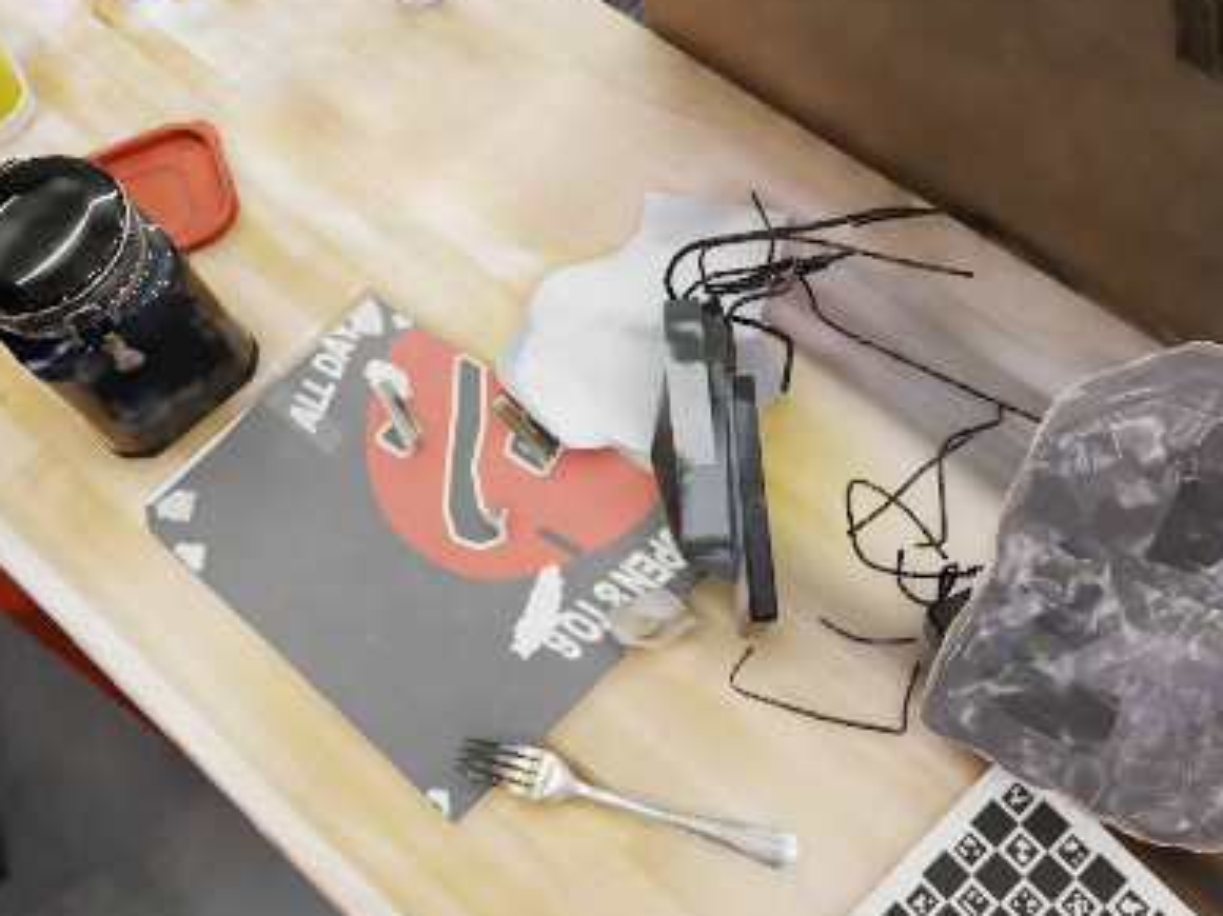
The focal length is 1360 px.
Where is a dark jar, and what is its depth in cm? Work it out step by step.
Position in the image: (90, 345)
Edges: (22, 362), (164, 232)
Apparent size = √((164 - 22)² + (362 - 232)²) = 193 px
Real size ≈ 11.3 cm
Depth = focal length × real size / apparent size = 1360 × 11.3 / 193 = 79.6 cm
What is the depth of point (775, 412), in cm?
88.5
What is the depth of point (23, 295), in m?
0.768
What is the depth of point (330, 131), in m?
1.022
